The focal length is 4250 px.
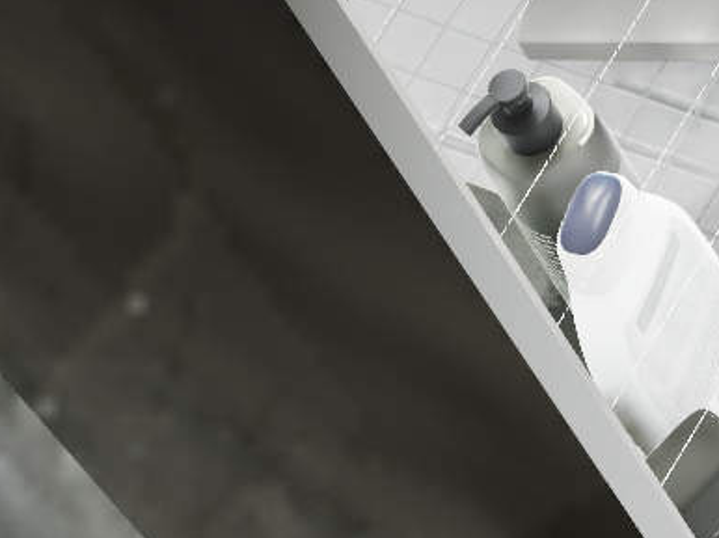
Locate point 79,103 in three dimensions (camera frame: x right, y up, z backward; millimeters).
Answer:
(-117, 69, -1773)

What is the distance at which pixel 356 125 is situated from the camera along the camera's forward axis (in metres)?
1.601

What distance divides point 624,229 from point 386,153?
0.444m

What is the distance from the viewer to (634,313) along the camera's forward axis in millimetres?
2061

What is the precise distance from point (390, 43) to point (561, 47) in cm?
17.2

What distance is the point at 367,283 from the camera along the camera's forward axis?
1767 mm

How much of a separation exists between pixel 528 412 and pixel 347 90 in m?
0.268

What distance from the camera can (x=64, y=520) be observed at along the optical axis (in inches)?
93.15

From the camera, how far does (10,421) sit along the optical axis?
2.298m

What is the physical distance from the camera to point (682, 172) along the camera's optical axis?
3460 mm

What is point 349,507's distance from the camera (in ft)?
6.915

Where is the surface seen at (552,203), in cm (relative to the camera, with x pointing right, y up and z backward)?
(9.6, 3.3, -212.2)

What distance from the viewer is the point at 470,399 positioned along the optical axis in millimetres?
1829

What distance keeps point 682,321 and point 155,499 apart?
36.6cm

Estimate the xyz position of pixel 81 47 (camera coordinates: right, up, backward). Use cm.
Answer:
(-11.2, 8.9, -170.6)

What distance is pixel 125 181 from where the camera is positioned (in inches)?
72.22

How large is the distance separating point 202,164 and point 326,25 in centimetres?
21.3

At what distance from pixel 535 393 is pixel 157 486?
1.859 feet
